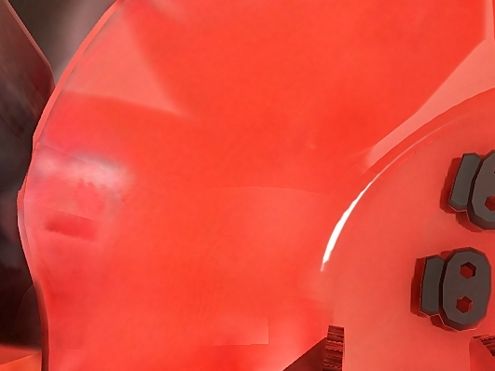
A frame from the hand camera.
Question: How far is the surface at 193,169 displaced vertically from the end effector's aim, in the end effector frame (mm)?
Answer: 25mm up.

Question: Please say if the surface at 193,169 is on the left or right of the tool.
Answer: Left, that's it.

Question: How far off are the gripper fingertips from the dark grey cord lock at 441,276 (mm)?
Answer: About 64mm straight-line.

Question: please estimate depth for the surface at 193,169
Answer in mm.
Answer: It's 172mm away.

